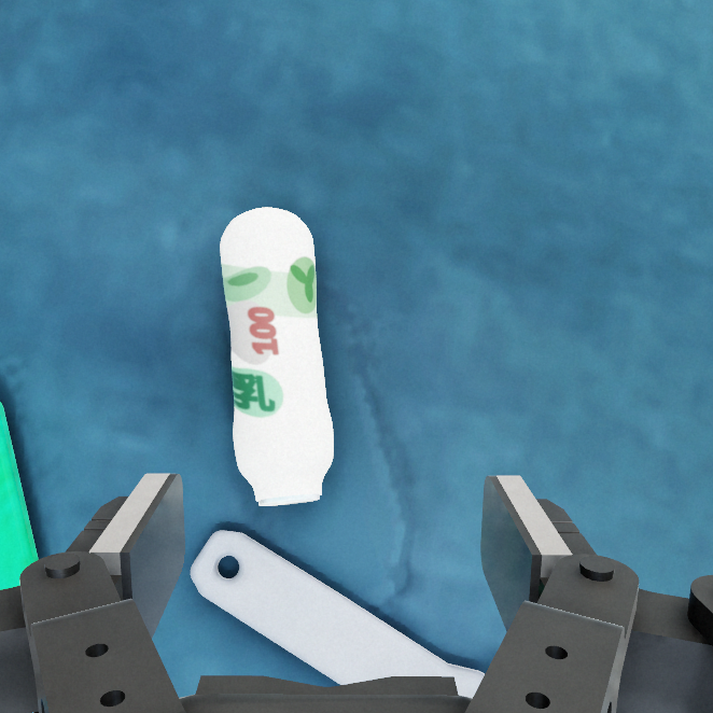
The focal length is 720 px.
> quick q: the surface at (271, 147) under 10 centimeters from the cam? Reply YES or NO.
NO.
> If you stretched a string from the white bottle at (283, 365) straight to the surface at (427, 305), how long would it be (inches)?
Approximately 3.0 inches.
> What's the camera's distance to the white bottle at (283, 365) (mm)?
Approximately 250 millimeters.
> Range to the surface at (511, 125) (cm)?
Approximately 32.0 centimeters.
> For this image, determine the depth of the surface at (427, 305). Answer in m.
Approximately 0.297 meters.
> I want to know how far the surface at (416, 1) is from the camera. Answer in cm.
Approximately 33.4 centimeters.
